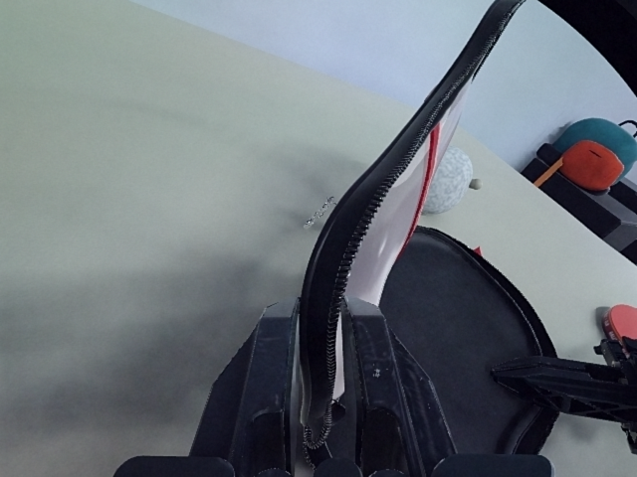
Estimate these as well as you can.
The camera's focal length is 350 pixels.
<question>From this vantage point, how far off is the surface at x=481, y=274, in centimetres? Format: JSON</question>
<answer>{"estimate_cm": 35}</answer>
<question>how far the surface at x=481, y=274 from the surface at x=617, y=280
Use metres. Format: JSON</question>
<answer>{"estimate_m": 0.39}</answer>
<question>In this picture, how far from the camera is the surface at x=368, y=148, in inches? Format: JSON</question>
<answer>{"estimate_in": 20}</answer>
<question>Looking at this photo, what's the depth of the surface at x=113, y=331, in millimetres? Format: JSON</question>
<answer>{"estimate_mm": 157}</answer>
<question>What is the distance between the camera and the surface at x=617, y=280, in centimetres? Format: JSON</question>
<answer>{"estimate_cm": 57}</answer>
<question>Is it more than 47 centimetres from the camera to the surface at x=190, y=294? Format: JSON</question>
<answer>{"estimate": false}</answer>
